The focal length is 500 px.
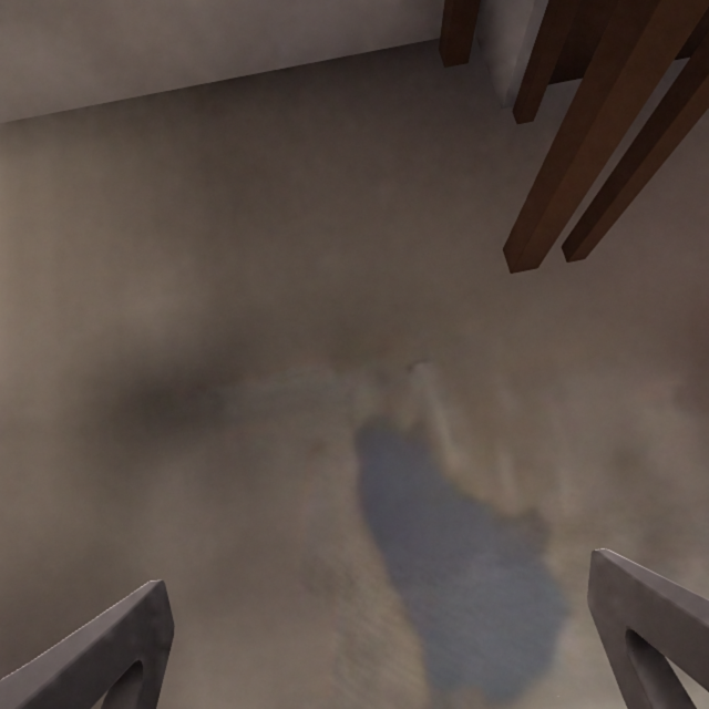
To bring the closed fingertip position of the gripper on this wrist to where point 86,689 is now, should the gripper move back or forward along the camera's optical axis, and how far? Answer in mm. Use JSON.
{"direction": "back", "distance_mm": 29}

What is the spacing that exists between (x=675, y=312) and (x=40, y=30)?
1.416 metres

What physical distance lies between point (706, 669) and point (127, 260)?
1.179 metres

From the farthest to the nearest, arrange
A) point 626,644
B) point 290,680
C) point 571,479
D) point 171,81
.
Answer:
1. point 171,81
2. point 571,479
3. point 290,680
4. point 626,644

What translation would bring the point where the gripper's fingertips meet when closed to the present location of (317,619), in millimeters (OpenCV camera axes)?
(-68, 407, 752)

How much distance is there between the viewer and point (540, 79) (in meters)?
1.023

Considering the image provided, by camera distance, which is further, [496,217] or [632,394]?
[496,217]

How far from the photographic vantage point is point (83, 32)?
105.2 centimetres

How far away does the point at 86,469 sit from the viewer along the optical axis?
95.5cm

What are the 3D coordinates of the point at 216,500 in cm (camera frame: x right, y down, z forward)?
(-25.6, 27.1, 92.6)

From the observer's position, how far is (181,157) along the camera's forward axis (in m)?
1.161

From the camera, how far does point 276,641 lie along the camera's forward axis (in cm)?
85.1

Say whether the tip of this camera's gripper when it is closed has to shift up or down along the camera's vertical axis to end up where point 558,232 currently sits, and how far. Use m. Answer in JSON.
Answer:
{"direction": "up", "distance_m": 0.270}

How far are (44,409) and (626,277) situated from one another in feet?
3.951

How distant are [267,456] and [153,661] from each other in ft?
2.843

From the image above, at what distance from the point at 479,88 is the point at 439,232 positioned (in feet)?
1.310

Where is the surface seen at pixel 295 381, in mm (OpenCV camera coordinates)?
(-117, 54, 986)

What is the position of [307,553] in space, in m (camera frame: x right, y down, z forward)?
(-0.084, 0.356, 0.891)

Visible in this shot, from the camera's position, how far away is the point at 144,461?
3.131ft

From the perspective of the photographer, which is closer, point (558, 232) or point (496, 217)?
point (558, 232)

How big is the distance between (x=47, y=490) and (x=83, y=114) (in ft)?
2.910

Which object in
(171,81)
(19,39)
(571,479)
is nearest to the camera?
(571,479)

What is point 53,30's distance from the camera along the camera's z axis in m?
1.036

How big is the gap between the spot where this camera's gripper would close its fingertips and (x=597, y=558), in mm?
45

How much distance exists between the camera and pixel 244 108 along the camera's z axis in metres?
1.195

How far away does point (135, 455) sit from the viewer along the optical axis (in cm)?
95.8

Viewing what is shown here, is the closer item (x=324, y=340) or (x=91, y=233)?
(x=324, y=340)
